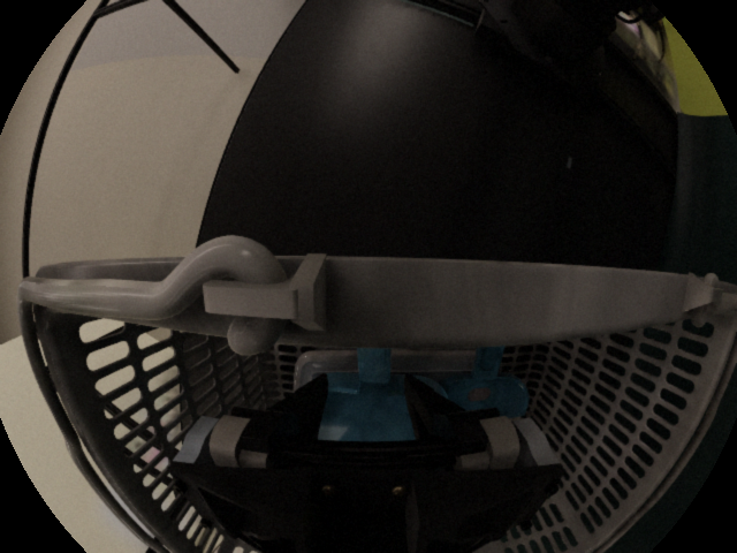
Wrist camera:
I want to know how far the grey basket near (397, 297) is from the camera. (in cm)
Roughly 5.3 centimeters.
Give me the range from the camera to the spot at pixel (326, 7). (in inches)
Roughly 9.3 inches.
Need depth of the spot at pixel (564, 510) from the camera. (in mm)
Roughly 182 millimeters.
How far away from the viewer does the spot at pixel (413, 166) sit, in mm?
Roughly 281 millimeters.
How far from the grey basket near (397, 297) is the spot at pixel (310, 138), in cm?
Roughly 28.3 centimeters.
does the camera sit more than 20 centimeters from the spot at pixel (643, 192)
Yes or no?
Yes.
